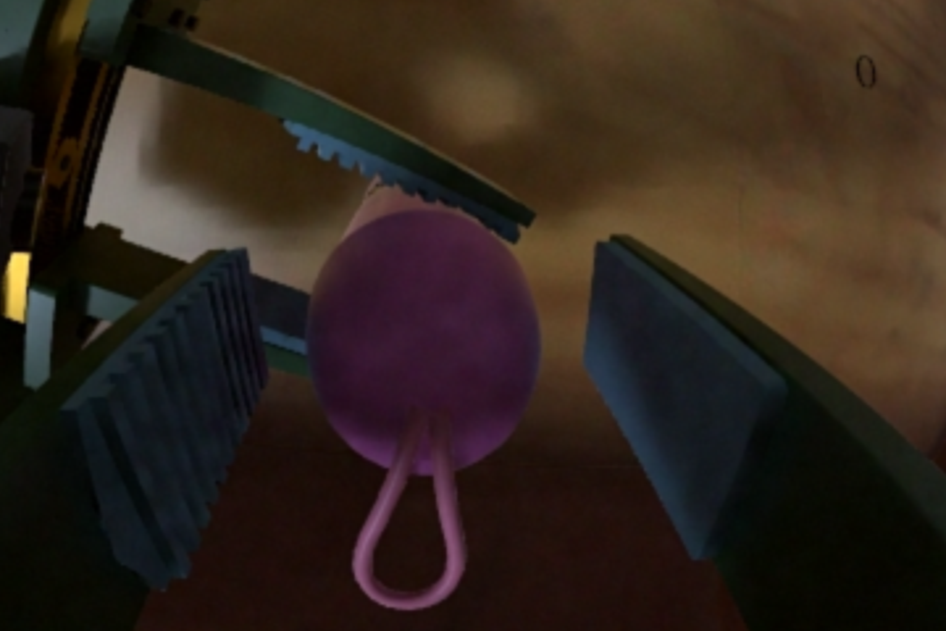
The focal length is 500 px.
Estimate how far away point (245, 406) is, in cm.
7.5
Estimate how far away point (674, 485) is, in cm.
5.1
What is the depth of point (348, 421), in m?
0.060
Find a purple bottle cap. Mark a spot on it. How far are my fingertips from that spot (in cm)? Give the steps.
Where the fingertips would meet: at (421, 309), depth ≈ 8.1 cm
Purple bottle cap: at (455, 358), depth ≈ 5.5 cm
Forward = object depth - fingertip depth = 5.5 - 8.1 = -2.6 cm
Right of the fingertips ≈ 0.3 cm
Down from the fingertips ≈ 0.8 cm
Total distance = sqrt(forward^2 + right^2 + down^2) = sqrt((-2.6)^2 + 0.3^2 + 0.8^2) = 2.7 cm
